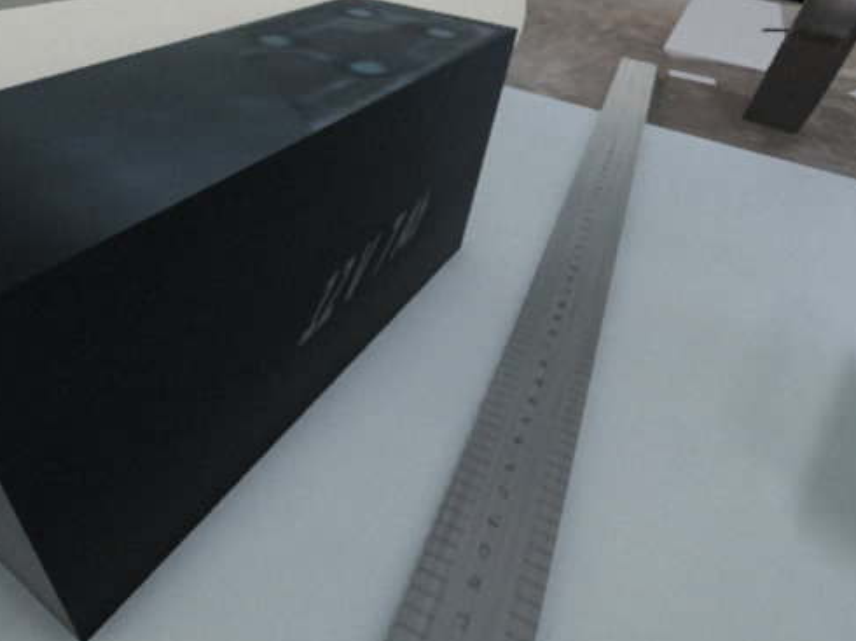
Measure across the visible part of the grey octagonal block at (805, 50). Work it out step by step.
Real size ~ 3.9 cm
Edge pixels: (784, 39), (839, 69)
Apparent size = sqrt((839 - 784)**2 + (69 - 39)**2) = 63 px
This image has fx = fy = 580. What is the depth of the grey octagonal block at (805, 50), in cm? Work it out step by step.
Depth = focal length * real size / apparent size = 580 * 3.9 / 63 = 35.9 cm
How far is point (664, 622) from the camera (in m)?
0.147
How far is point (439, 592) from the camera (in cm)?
14.3
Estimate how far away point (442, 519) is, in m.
0.158
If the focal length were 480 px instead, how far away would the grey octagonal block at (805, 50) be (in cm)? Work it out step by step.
Depth = focal length * real size / apparent size = 480 * 3.9 / 63 = 29.7 cm
